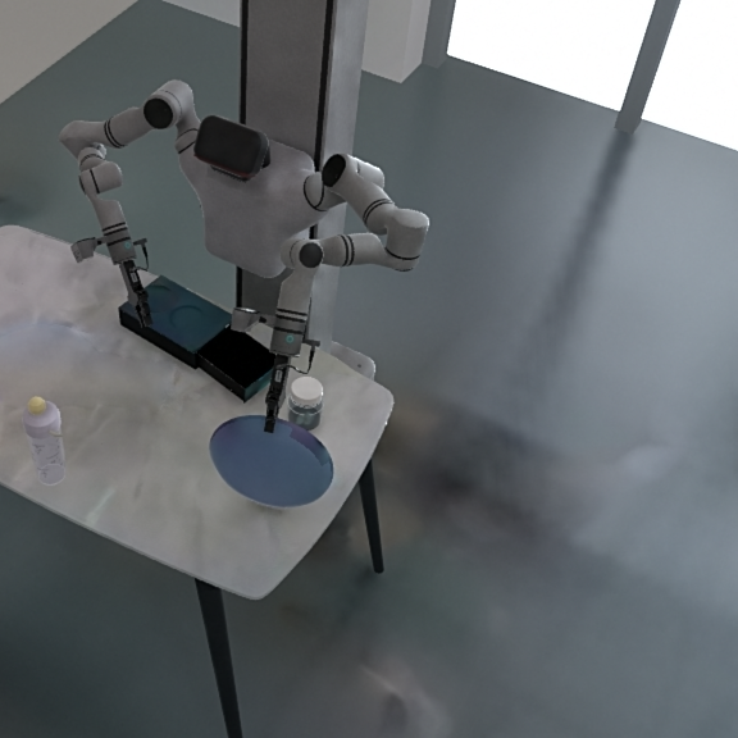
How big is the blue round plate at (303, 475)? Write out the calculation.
Real size ≈ 24.3 cm
Edges: (214, 432), (327, 489)
Size in the image = √((327 − 214)² + (489 − 432)²) = 127 px
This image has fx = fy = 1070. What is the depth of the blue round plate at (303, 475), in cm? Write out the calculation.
Distance = focal length × real size / size in the image = 1070 × 24.3 / 127 = 204.7 cm
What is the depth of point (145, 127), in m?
2.367
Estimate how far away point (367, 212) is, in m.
2.073
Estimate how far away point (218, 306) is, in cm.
254.4
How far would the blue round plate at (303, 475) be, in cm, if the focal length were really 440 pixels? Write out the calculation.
Distance = focal length × real size / size in the image = 440 × 24.3 / 127 = 84.2 cm
